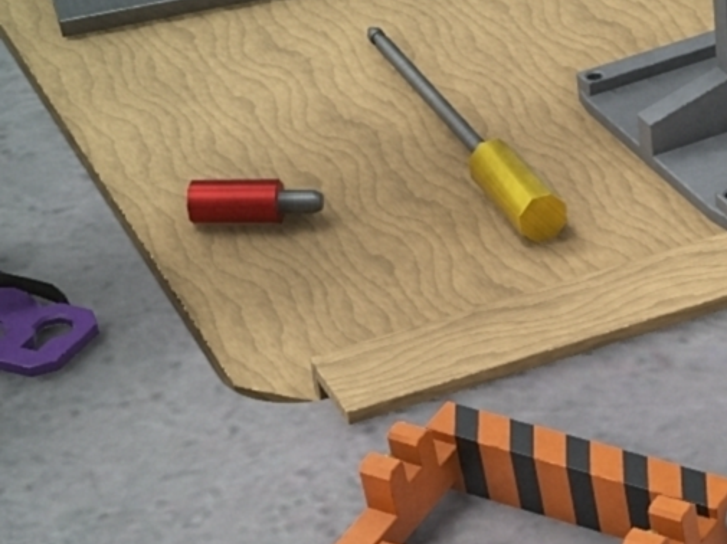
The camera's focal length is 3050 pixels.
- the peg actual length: 4 centimeters
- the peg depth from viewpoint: 100 centimeters
